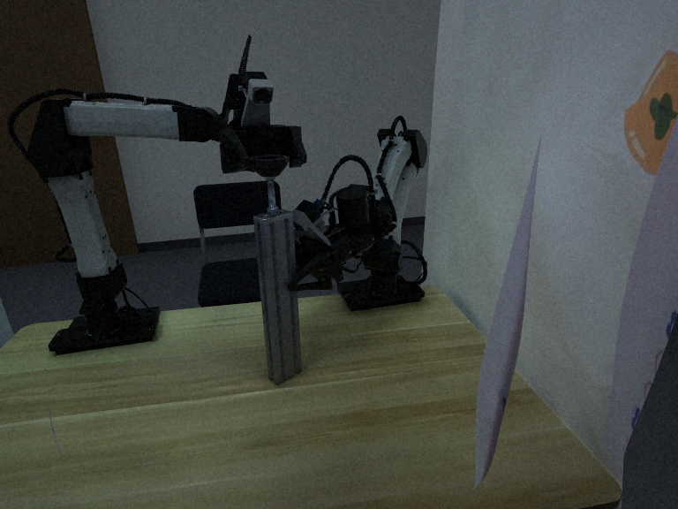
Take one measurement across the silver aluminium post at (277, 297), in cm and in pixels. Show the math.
True size ≈ 6.2 cm
Endpoints: (261, 298), (297, 296)
Size in pixels = √((297 − 261)² + (298 − 296)²) = 36 px
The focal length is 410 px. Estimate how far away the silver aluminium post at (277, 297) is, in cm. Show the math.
Depth = focal length × true size / size in pixels = 410 × 6.2 / 36 = 70.6 cm
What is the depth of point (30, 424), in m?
0.649
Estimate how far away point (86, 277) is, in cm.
77.7
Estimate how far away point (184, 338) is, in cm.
87.2
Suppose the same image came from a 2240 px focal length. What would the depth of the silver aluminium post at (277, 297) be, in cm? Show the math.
Depth = focal length × true size / size in pixels = 2240 × 6.2 / 36 = 385.8 cm
